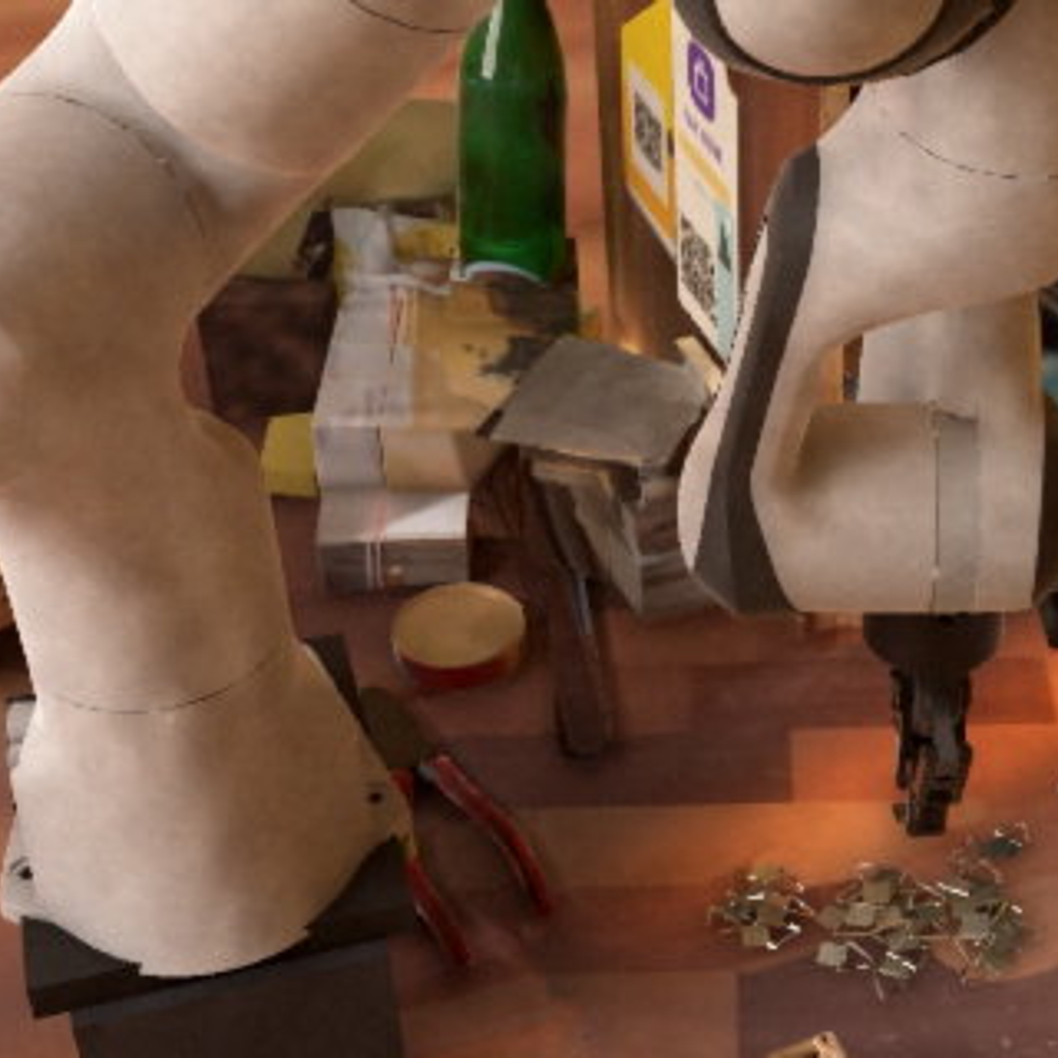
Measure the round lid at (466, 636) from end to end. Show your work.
True span ≈ 8.0 cm
Opposite edges: (393, 636), (524, 636)
Span in pixels = 524 − 393 = 131 px
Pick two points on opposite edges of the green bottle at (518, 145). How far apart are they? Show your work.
True span ≈ 7.4 cm
Opposite edges: (457, 145), (568, 145)
Span in pixels = 568 − 457 = 111 px
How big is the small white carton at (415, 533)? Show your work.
True span ≈ 9.9 cm
Opposite edges: (314, 539), (472, 530)
Span in pixels = √((472 − 314)² + (539 − 530)²) = 158 px
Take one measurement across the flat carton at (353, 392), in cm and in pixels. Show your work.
True span ≈ 4.4 cm
Opposite edges: (321, 389), (386, 395)
Span in pixels = √((386 − 321)² + (395 − 389)²) = 65 px
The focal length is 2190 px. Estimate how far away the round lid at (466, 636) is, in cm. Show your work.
Depth = focal length × true span ÷ span in pixels = 2190 × 8.0 ÷ 131 = 133.7 cm
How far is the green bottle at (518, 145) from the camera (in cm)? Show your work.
Depth = focal length × true span ÷ span in pixels = 2190 × 7.4 ÷ 111 = 146.0 cm
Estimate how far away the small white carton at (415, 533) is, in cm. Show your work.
Depth = focal length × true span ÷ span in pixels = 2190 × 9.9 ÷ 158 = 137.2 cm
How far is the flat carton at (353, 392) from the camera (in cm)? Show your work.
Depth = focal length × true span ÷ span in pixels = 2190 × 4.4 ÷ 65 = 148.2 cm
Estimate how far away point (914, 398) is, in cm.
102.2
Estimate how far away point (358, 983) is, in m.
0.995
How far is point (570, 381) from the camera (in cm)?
137.8
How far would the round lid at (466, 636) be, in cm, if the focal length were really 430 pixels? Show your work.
Depth = focal length × true span ÷ span in pixels = 430 × 8.0 ÷ 131 = 26.3 cm
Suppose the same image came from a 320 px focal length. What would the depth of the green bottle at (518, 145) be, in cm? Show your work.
Depth = focal length × true span ÷ span in pixels = 320 × 7.4 ÷ 111 = 21.3 cm
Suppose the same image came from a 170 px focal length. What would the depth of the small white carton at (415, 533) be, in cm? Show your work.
Depth = focal length × true span ÷ span in pixels = 170 × 9.9 ÷ 158 = 10.7 cm
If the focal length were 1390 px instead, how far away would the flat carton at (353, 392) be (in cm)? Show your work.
Depth = focal length × true span ÷ span in pixels = 1390 × 4.4 ÷ 65 = 94.1 cm
